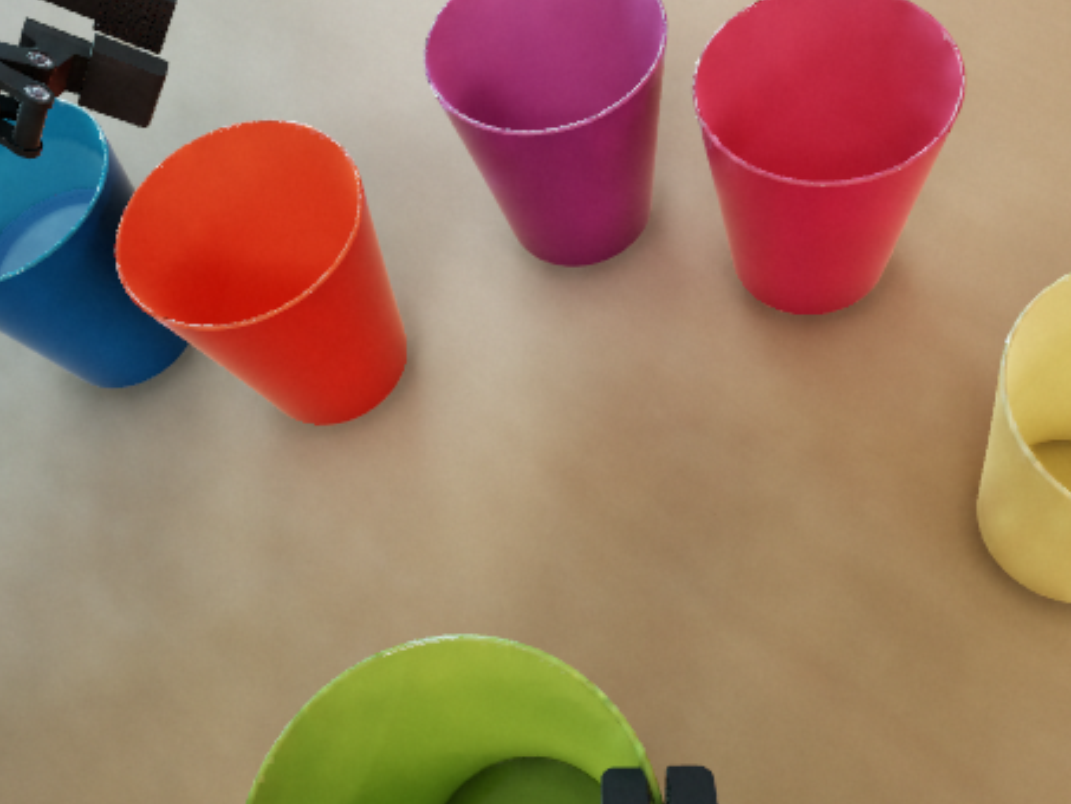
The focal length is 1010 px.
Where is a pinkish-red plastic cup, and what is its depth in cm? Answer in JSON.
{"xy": [793, 100], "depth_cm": 33.3}
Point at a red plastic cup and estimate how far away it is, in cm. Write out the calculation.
Position in the image: (223, 275)
Edges: (158, 165), (406, 346)
Size in the image = √((406 − 158)² + (346 − 165)²) = 307 px
Real size ≈ 9.4 cm
Depth = focal length × real size ÷ size in the image = 1010 × 9.4 ÷ 307 = 30.9 cm
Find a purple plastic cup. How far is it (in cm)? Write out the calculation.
Position in the image: (511, 46)
Edges: (435, 96), (659, 117)
Size in the image = √((659 − 435)² + (117 − 96)²) = 225 px
Real size ≈ 7.0 cm
Depth = focal length × real size ÷ size in the image = 1010 × 7.0 ÷ 225 = 31.4 cm
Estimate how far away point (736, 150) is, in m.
0.336
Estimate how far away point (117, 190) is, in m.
0.316
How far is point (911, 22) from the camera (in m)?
0.295
